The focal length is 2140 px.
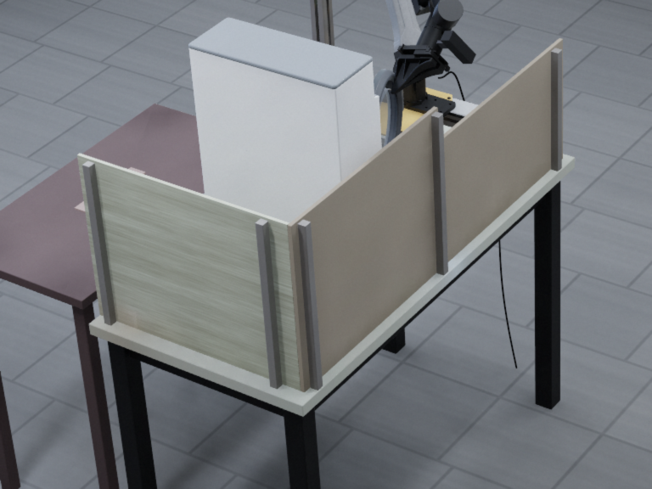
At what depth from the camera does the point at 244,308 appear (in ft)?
14.624

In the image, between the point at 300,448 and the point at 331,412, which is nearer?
the point at 300,448

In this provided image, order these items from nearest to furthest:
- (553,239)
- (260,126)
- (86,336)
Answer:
(260,126)
(86,336)
(553,239)

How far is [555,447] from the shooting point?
5440 millimetres

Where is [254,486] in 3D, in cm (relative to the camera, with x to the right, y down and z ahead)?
(-18.0, 60.8, 538.1)

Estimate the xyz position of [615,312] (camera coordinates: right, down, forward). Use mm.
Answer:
(800, 189, 5915)

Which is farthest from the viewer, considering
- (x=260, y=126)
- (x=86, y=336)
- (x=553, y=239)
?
(x=553, y=239)

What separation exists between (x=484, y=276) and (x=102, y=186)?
1.832 m

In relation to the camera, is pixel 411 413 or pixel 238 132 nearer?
pixel 238 132

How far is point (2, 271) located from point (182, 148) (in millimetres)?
644

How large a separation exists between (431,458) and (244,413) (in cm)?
53.4

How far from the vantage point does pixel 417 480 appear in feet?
17.595

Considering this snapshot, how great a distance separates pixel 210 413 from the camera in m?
5.644

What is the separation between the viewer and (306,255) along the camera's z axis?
14.091 feet

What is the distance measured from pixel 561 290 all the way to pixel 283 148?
1.733 m

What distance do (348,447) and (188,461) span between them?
412 millimetres

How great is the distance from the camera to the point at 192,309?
4560 mm

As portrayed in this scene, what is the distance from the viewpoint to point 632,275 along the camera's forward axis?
6.062 metres

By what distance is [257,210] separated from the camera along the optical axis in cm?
463.4

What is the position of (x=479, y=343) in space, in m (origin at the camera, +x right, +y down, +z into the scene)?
(0.417, 0.269, 5.833)

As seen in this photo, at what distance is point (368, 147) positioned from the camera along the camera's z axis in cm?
449.6

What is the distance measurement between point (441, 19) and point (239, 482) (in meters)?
1.418

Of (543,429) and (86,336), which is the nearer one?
(86,336)
